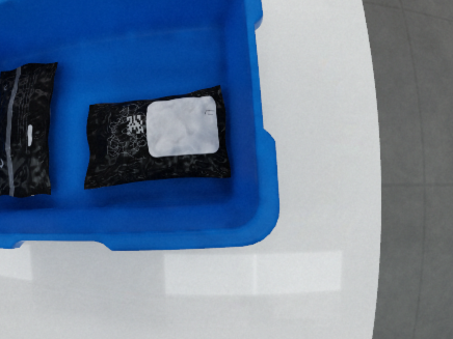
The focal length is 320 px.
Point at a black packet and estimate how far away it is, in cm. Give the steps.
Location: (198, 137)
Edges: (150, 99), (157, 180)
Apparent span = √((157 - 150)² + (180 - 99)²) = 81 px
True span ≈ 7.1 cm
Distance from the camera = focal length · true span / apparent span = 320 · 7.1 / 81 = 28.0 cm
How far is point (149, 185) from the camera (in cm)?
28.7
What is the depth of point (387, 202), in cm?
85.0
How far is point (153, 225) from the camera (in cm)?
21.8
